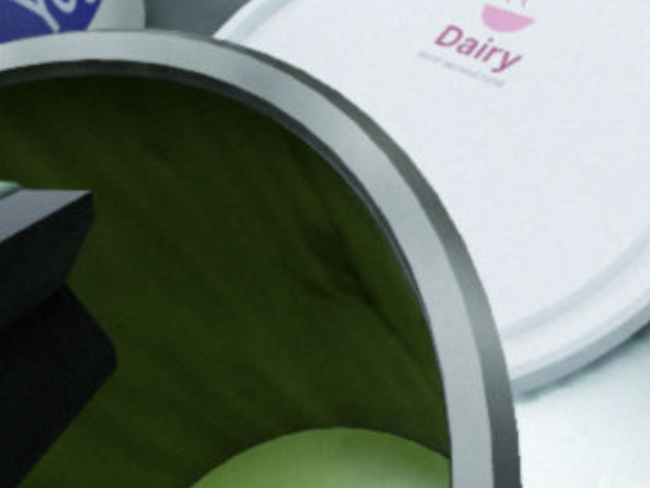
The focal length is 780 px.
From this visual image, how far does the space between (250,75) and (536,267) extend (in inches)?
7.22

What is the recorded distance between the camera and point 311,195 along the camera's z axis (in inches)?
5.99

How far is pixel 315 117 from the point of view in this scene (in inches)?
4.98

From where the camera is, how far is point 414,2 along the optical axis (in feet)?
1.31

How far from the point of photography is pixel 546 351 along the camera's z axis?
0.27 metres

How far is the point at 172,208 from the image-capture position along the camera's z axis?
19.3cm

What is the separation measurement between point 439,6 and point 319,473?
0.23m

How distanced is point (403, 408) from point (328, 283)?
0.258 feet

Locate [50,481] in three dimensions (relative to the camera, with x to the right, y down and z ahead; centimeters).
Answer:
(-8.7, 7.7, 25.6)

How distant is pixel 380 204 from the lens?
0.11 m

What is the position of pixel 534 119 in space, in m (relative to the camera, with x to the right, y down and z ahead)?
(0.090, -0.053, 0.331)

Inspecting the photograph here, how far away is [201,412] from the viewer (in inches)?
10.88

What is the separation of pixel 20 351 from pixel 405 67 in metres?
0.32

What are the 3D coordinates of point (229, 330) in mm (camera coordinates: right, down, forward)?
(-28, 27, 240)

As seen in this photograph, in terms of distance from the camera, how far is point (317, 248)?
17.7cm

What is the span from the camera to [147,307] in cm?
23.0

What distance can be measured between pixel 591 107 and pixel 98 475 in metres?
0.24
